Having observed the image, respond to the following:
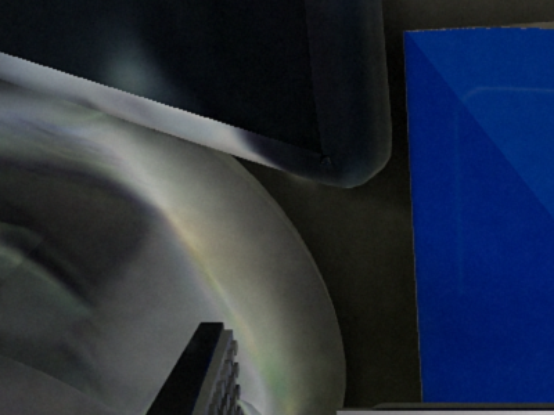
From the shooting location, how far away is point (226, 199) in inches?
12.62

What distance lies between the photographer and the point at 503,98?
236 mm

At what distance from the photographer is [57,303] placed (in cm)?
29.6

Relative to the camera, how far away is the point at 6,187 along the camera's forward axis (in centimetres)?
28.5

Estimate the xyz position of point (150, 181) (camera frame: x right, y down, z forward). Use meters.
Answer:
(-0.036, -0.008, 0.302)

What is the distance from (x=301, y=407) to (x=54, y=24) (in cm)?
14.0

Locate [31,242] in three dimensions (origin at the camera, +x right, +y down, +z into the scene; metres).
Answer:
(-0.065, 0.009, 0.286)

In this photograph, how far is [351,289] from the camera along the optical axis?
1.150ft

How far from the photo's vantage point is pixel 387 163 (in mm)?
334

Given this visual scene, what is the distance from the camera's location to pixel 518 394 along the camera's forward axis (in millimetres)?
260

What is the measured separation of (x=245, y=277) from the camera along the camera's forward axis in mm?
312

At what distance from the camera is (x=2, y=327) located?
296 mm

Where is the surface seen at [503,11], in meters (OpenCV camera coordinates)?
(0.070, -0.060, 0.307)
